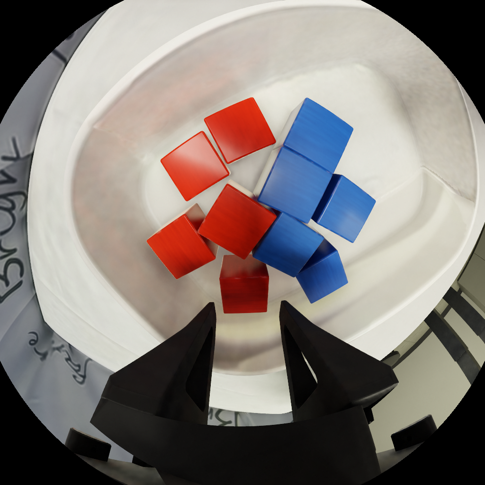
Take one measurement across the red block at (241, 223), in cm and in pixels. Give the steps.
True span ≈ 3.1 cm
Opposite edges: (212, 205), (262, 236)
Span in pixels = sqrt((262 - 212)^2 + (236 - 205)^2) = 59 px
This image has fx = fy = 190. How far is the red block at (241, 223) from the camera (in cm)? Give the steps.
Depth = focal length * true span / span in pixels = 190 * 3.1 / 59 = 10.0 cm
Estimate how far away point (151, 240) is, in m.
0.10
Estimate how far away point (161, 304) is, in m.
0.10
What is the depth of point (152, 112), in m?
0.07
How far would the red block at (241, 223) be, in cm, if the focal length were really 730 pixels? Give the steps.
Depth = focal length * true span / span in pixels = 730 * 3.1 / 59 = 38.4 cm
